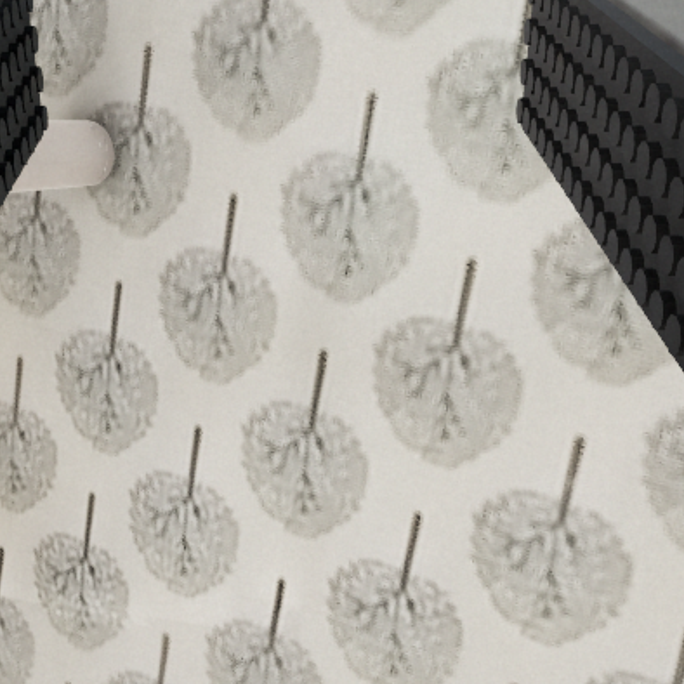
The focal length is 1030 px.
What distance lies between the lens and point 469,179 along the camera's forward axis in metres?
0.323

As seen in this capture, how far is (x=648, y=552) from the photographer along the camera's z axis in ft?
1.056

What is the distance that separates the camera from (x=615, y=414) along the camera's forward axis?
31.8 cm

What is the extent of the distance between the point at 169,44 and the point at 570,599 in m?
0.232

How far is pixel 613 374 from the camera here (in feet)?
1.036

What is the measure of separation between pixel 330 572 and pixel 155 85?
186 millimetres

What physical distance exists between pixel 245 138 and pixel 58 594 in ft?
0.698

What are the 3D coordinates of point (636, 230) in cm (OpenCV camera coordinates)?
(2.4, -0.9, 8.6)

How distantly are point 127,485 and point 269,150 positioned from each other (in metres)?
0.147

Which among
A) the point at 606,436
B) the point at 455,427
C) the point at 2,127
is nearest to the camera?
the point at 2,127

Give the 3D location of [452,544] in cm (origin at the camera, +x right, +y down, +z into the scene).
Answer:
(3.7, 6.8, 34.9)

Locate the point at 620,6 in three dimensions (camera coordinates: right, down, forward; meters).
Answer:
(0.026, -0.032, 0.098)

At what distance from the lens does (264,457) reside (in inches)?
14.76

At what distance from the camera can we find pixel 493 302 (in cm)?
32.7

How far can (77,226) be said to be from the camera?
1.286ft

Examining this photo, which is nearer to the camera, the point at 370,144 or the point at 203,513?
the point at 370,144

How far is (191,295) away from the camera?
0.375 metres

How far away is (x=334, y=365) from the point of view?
35.6 cm

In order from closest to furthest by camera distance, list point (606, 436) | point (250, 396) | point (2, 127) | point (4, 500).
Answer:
point (2, 127)
point (606, 436)
point (250, 396)
point (4, 500)

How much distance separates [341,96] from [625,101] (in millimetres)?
253

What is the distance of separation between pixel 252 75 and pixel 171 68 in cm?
3.4

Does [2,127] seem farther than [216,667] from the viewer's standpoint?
No

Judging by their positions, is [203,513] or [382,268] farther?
[203,513]
